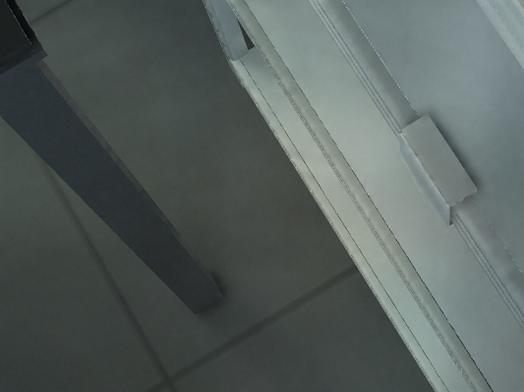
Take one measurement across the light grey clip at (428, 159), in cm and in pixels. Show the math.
True size ≈ 6.0 cm
Endpoints: (407, 126), (457, 203)
Apparent size = √((457 − 407)² + (203 − 126)²) = 92 px
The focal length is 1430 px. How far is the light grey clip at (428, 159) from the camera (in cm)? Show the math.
Distance from the camera = focal length × true size / apparent size = 1430 × 6.0 / 92 = 93.3 cm
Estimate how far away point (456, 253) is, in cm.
151.4
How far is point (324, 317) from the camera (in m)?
2.21
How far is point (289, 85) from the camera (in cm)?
157.5
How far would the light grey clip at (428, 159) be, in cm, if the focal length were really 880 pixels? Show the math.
Distance from the camera = focal length × true size / apparent size = 880 × 6.0 / 92 = 57.4 cm
